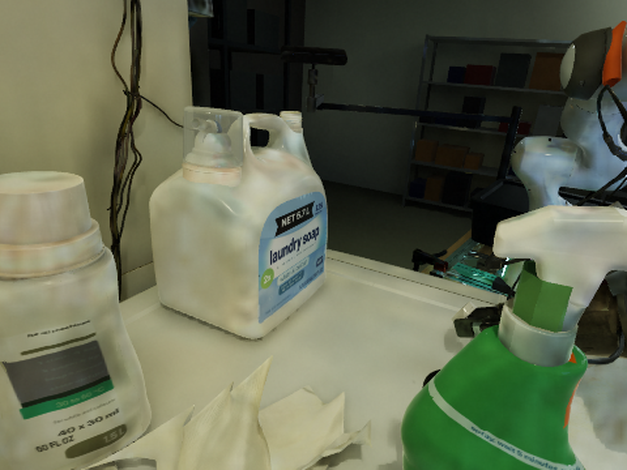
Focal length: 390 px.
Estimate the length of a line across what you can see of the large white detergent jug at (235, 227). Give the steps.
Actual size ~ 22.8 cm
Edges: (151, 234), (327, 220)
Size in pixels = sqrt((327 - 151)**2 + (234 - 220)**2) = 177 px
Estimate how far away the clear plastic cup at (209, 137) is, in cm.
39.6
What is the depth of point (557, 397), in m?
0.17
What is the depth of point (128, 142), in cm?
61.6
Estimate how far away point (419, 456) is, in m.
0.20
